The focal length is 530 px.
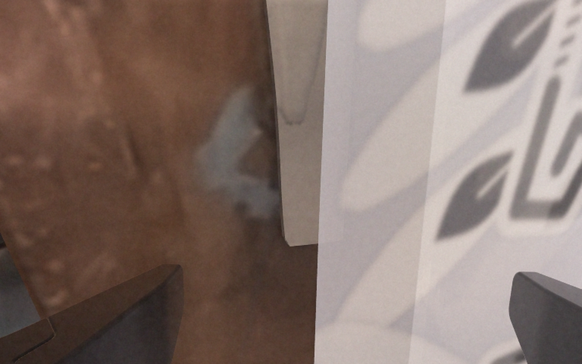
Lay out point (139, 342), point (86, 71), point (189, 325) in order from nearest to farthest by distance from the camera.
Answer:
point (139, 342)
point (86, 71)
point (189, 325)

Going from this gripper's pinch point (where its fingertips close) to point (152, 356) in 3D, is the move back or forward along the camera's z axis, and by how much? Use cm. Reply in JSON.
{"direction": "back", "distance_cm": 2.1}

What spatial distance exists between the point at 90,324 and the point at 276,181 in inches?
2.71

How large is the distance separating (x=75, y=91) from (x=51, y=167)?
1.7cm

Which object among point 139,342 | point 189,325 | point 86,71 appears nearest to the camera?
point 139,342

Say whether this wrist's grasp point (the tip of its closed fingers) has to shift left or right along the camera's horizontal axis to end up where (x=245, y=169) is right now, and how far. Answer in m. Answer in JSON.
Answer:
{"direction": "left", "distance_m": 0.023}

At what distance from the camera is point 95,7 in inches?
4.30

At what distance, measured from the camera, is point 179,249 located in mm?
131

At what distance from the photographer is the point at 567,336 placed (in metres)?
0.090

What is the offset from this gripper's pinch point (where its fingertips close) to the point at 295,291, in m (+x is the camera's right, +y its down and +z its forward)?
(-0.010, 0.007, 0.035)

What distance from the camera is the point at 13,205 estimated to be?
113 millimetres

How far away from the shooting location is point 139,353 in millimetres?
87

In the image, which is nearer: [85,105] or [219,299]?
[85,105]

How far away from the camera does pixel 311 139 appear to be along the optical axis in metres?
0.134

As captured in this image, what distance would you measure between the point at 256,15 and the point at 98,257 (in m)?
0.067

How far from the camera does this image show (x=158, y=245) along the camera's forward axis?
0.422 feet

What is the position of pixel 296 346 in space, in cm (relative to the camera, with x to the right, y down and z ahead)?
(0.2, 4.7, 15.4)

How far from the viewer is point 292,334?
0.499 feet

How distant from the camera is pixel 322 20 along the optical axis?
0.415 feet

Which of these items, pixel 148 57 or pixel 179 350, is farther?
pixel 179 350

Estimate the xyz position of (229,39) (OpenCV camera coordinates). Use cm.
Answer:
(-1.4, -3.3, 12.2)

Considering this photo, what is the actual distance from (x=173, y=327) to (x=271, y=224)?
0.143ft

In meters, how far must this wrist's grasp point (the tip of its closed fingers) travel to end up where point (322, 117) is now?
0.045

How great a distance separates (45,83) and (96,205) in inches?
1.12

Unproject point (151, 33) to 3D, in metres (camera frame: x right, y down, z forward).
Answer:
(-0.030, -0.032, 0.115)

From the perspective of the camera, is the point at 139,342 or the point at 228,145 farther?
the point at 228,145
